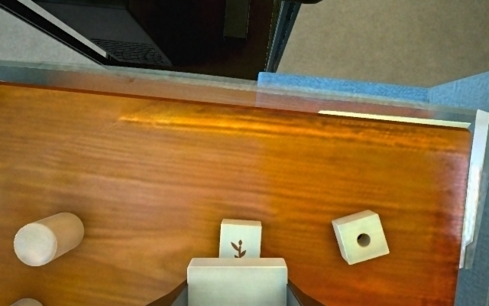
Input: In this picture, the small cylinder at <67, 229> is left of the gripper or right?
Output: left
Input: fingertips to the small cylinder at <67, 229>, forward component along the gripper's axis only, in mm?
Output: 13 mm
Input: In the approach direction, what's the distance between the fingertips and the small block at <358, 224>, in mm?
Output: 13 mm
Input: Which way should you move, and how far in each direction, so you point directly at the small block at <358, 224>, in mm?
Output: 86 mm to the right, then 39 mm up
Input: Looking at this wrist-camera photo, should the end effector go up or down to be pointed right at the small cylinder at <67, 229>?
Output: up
